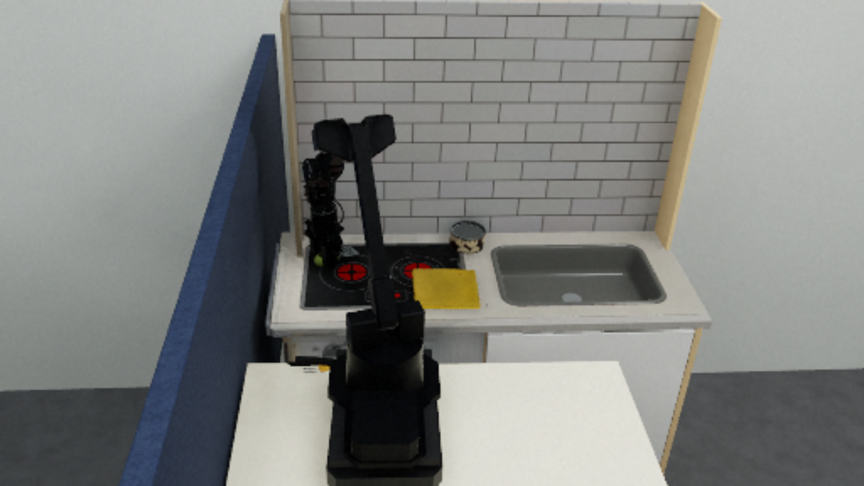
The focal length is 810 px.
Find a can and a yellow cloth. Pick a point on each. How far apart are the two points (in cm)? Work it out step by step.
Can: at (473, 242), depth ≈ 147.5 cm
Yellow cloth: at (456, 287), depth ≈ 138.7 cm
Difference across the image ≈ 8.5 cm
Depth difference = 147.5 - 138.7 = 8.8 cm
Distance = sqrt(difference across the image^2 + depth difference^2) = sqrt(8.5^2 + 8.8^2) = 12.2 cm
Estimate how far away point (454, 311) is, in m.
1.34
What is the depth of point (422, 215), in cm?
152.2
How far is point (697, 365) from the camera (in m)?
2.33
